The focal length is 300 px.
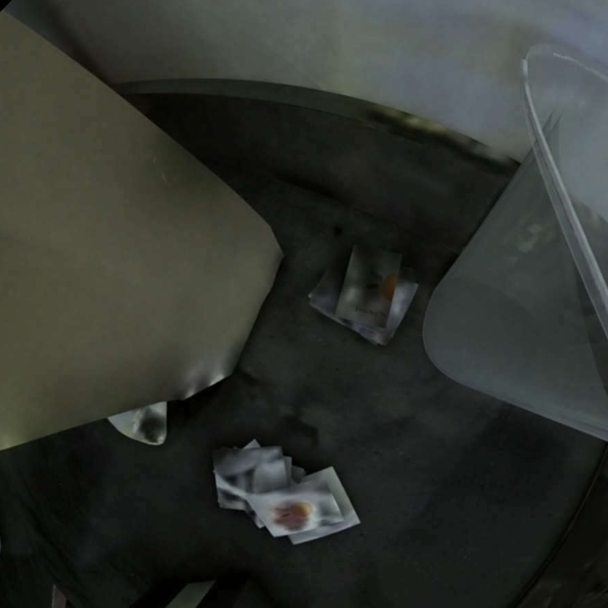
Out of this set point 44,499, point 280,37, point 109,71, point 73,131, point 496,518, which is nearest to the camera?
point 73,131

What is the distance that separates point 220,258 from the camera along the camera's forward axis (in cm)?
15.9

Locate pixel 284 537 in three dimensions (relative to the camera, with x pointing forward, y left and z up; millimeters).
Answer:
(185, 17, -181)

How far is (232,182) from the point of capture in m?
0.27

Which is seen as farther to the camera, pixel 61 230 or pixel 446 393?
pixel 446 393

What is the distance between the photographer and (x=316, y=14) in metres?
0.10

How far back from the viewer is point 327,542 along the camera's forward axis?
179mm

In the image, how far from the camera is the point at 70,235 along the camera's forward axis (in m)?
0.08

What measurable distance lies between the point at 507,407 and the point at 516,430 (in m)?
0.02

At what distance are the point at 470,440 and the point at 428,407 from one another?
4.4 centimetres

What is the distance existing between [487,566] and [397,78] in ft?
1.16

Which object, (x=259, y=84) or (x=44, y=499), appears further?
(x=44, y=499)

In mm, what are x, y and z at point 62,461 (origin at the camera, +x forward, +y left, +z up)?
(232, 278, -174)

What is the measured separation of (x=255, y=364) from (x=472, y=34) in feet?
0.80

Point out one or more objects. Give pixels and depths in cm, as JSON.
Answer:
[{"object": "flat grey rectangle", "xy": [318, 503], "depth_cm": 17.1}]

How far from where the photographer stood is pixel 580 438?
16.0 centimetres

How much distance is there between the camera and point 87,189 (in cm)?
8.2

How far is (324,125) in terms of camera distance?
164 millimetres
